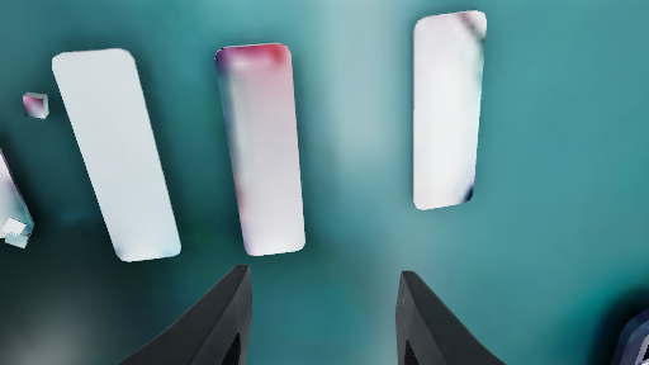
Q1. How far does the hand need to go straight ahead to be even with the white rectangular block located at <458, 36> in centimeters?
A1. 4.6

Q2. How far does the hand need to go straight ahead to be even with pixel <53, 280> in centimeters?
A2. 2.8

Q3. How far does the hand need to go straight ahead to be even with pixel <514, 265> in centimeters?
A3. 5.5

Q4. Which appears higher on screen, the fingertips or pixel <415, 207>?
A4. pixel <415, 207>

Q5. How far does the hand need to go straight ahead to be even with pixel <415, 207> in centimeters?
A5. 4.8

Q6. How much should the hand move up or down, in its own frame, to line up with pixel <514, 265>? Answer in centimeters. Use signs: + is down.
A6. 3.9

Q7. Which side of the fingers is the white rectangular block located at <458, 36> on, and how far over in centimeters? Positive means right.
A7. 3.3

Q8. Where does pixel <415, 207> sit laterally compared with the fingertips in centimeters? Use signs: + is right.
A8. 2.8

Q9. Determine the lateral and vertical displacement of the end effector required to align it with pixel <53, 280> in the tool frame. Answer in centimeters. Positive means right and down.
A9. (-8.5, 2.6)

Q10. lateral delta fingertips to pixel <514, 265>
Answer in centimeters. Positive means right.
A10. 6.8

